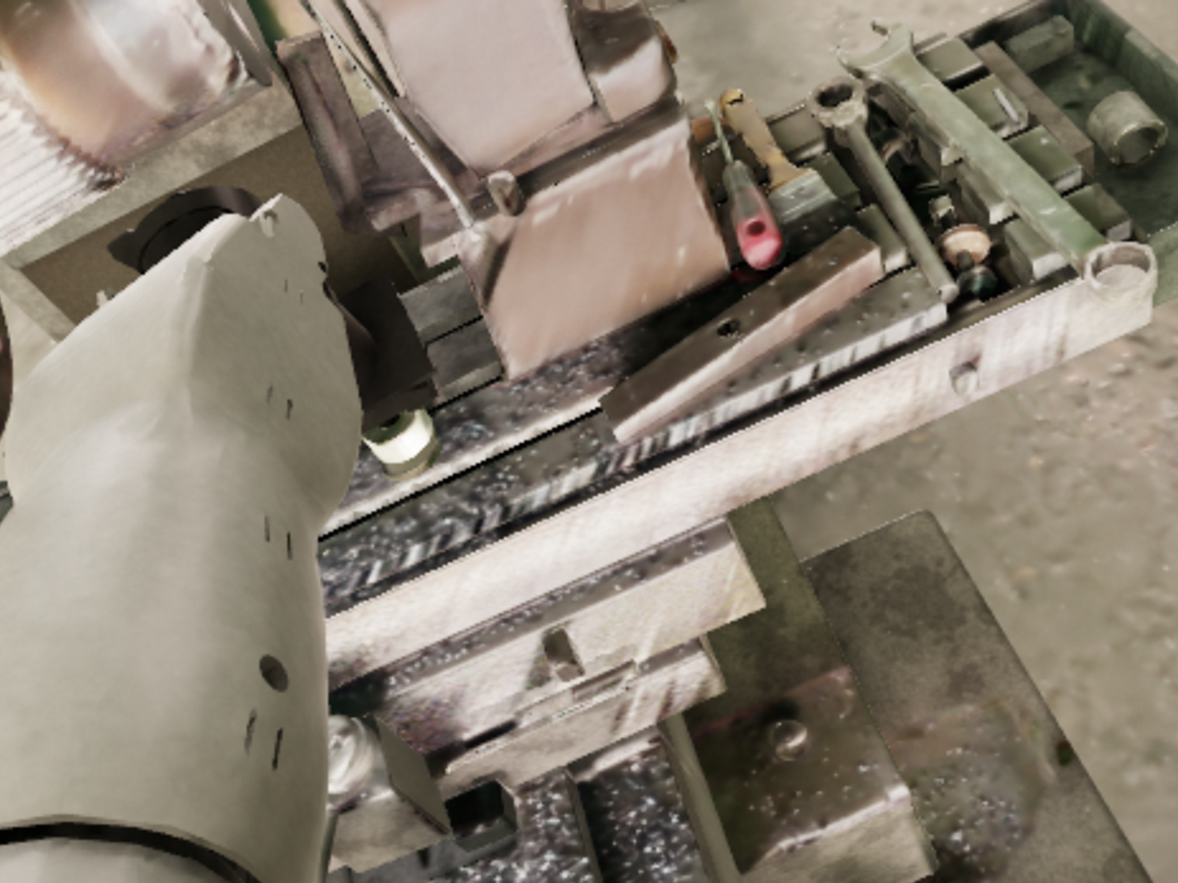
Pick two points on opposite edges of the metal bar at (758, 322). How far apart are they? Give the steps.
Physical size ~ 18.1 cm
Endpoints: (609, 422), (876, 244)
Apparent size = sqrt((876 - 609)**2 + (422 - 244)**2) = 321 px
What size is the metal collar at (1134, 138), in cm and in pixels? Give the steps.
Physical size ~ 4.7 cm
Endpoints: (1099, 103), (1153, 157)
Apparent size = sqrt((1153 - 1099)**2 + (157 - 103)**2) = 76 px
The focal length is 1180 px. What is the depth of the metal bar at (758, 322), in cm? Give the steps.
Distance = focal length * physical size / apparent size = 1180 * 18.1 / 321 = 66.5 cm
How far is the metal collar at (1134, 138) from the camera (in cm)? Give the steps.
Distance = focal length * physical size / apparent size = 1180 * 4.7 / 76 = 73.0 cm
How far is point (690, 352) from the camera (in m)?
0.68
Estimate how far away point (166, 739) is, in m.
0.26
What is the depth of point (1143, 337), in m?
1.78
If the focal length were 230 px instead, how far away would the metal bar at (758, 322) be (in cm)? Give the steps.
Distance = focal length * physical size / apparent size = 230 * 18.1 / 321 = 13.0 cm
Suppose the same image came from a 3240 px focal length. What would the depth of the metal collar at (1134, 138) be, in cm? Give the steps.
Distance = focal length * physical size / apparent size = 3240 * 4.7 / 76 = 200.4 cm
